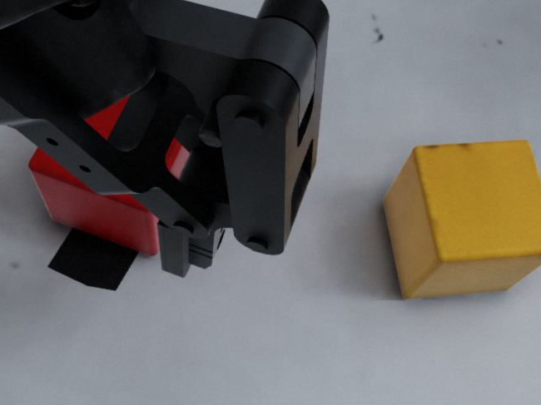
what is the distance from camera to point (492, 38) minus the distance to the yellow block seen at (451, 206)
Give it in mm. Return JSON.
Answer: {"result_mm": 98}
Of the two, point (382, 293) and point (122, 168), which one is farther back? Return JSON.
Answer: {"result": "point (382, 293)"}
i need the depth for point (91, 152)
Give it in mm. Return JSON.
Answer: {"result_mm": 133}
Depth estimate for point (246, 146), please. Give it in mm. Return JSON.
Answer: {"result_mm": 120}
